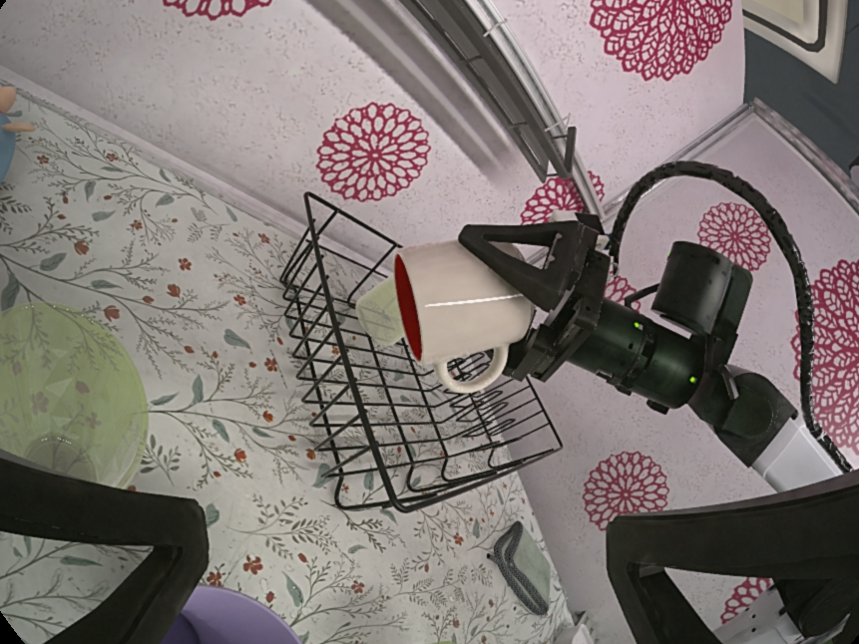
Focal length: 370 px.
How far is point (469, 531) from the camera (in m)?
0.434
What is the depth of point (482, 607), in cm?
35.1
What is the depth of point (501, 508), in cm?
52.8
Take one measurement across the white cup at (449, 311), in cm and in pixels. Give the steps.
Actual span ≈ 11.5 cm
Endpoints: (393, 263), (506, 360)
Span in the image = √((506 − 393)² + (360 − 263)²) = 149 px
